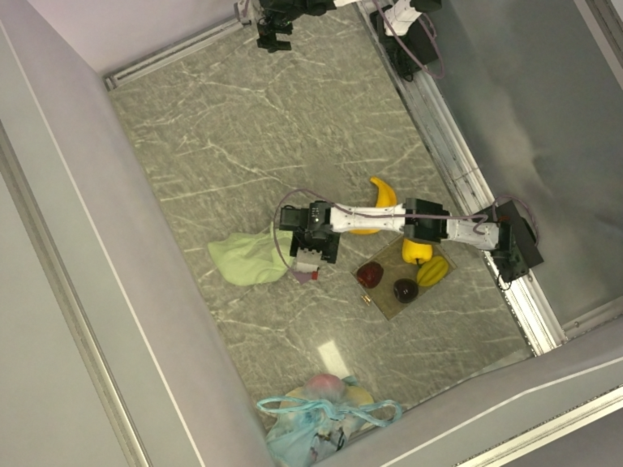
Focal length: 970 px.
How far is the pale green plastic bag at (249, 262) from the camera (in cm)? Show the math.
True span ≈ 14.4 cm
Edges: (239, 232), (256, 283)
Span in the image = √((256 − 239)² + (283 − 232)²) = 54 px
Depth = focal length × true span / span in the image = 970 × 14.4 / 54 = 258.7 cm
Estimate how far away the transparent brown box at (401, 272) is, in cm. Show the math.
True span ≈ 15.6 cm
Edges: (382, 248), (420, 295)
Span in the image = √((420 − 382)² + (295 − 248)²) = 60 px
Depth = focal length × true span / span in the image = 970 × 15.6 / 60 = 252.2 cm
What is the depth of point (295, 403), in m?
2.426
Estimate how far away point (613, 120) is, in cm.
256.2
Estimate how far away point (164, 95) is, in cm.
264.3
